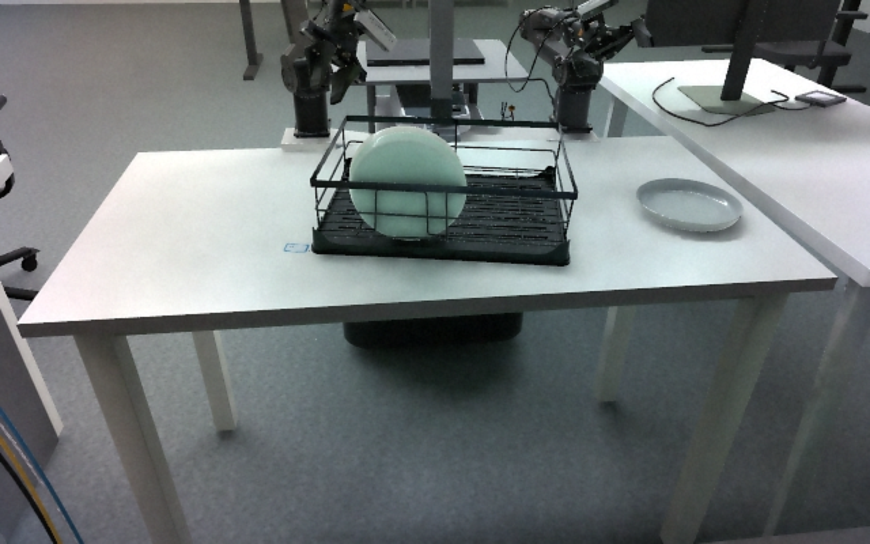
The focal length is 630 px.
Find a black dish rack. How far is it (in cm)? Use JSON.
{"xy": [329, 182], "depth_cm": 94.2}
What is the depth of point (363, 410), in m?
1.754
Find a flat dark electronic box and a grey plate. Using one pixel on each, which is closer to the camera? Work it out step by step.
Flat dark electronic box: pixel (828, 101), depth ≈ 165.6 cm
Grey plate: pixel (715, 214), depth ≈ 113.5 cm
Compare the depths: 113.5 < 165.6
Answer: grey plate
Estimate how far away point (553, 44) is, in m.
1.530
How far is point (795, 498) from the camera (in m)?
1.307
